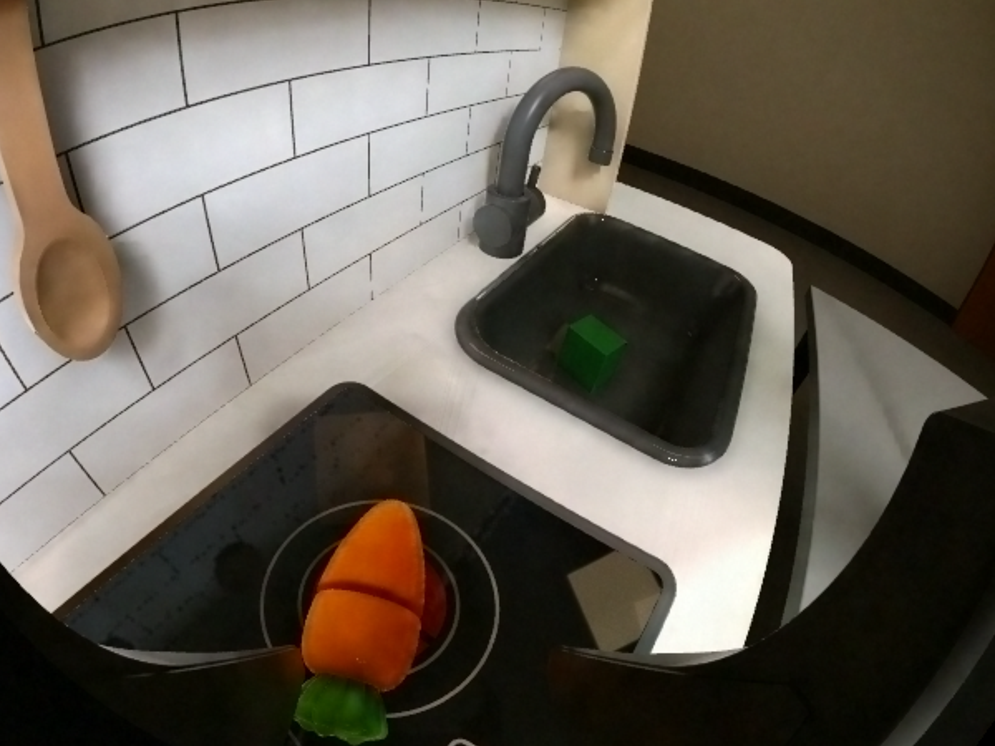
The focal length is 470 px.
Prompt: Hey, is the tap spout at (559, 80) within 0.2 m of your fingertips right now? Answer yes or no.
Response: no

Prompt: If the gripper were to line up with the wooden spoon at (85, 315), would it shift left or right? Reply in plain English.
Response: The answer is left.

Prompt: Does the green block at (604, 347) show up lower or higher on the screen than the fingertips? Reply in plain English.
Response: In the 2D image, the green block at (604, 347) appears higher than the fingertips.

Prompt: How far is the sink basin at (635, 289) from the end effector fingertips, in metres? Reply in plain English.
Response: Estimated at 0.386 m.

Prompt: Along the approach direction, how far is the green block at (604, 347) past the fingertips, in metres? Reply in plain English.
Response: Close to 0.216 m.

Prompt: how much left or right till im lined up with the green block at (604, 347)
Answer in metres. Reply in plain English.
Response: Something like 0.122 m right.

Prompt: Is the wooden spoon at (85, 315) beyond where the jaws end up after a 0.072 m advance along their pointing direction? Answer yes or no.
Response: no

